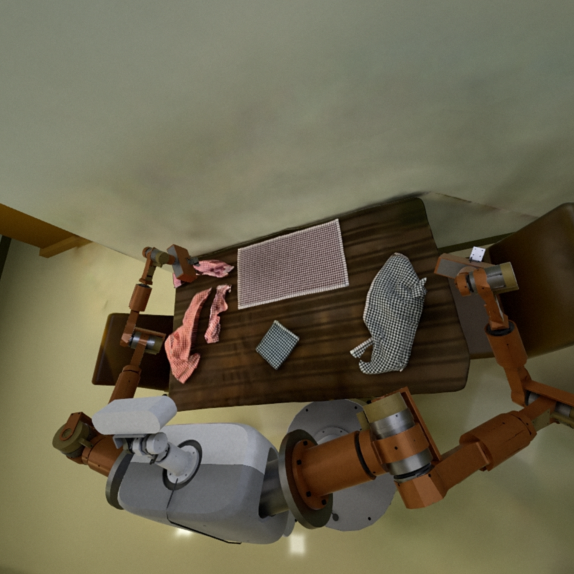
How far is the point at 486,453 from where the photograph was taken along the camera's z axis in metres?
0.531

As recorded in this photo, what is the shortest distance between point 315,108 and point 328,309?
0.691 meters

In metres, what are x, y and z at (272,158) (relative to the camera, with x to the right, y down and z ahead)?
(-0.046, -0.418, 0.990)

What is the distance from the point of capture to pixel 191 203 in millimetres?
1197

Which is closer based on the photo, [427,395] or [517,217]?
[517,217]

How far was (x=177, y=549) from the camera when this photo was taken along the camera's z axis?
6.442 ft

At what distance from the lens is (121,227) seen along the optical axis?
1342 mm

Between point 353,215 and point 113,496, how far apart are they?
1170mm

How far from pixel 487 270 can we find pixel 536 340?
561mm

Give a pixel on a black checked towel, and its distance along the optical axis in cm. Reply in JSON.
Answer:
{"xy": [399, 278], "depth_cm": 107.9}

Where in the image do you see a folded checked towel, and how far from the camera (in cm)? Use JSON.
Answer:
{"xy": [271, 343], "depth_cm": 124.5}

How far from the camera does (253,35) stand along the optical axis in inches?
25.62

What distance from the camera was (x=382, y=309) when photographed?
3.461 ft

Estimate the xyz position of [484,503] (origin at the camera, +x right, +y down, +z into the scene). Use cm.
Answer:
(90.6, 99.2, 137.2)

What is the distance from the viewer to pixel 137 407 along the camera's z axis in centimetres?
51.6

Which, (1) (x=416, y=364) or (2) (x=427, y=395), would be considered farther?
(2) (x=427, y=395)

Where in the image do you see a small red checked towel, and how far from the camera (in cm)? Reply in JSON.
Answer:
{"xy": [218, 300], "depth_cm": 143.0}

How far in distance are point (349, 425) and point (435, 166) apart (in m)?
1.149

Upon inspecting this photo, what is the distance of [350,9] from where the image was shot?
612 millimetres

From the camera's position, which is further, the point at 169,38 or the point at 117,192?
the point at 117,192
